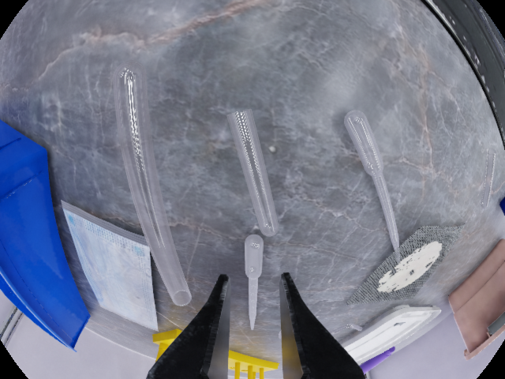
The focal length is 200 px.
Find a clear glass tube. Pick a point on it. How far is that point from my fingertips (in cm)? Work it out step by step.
Where the fingertips would meet: pixel (256, 288), depth ≈ 12.2 cm
Clear glass tube: pixel (249, 161), depth ≈ 9.6 cm
Ahead = object depth − fingertip depth = 9.6 − 12.2 = -2.6 cm
Right of the fingertips ≈ -0.4 cm
Down from the fingertips ≈ -7.8 cm
Total distance = √(ahead² + right² + down²) = √((-2.6)² + (-0.4)² + (-7.8)²) = 8.2 cm
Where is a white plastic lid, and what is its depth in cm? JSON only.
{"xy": [381, 332], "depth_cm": 24.6}
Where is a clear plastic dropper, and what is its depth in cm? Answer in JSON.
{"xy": [255, 252], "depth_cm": 12.2}
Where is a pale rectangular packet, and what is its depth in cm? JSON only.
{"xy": [102, 255], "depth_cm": 14.1}
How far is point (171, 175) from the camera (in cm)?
11.3
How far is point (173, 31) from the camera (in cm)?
7.5
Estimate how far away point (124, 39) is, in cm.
7.4
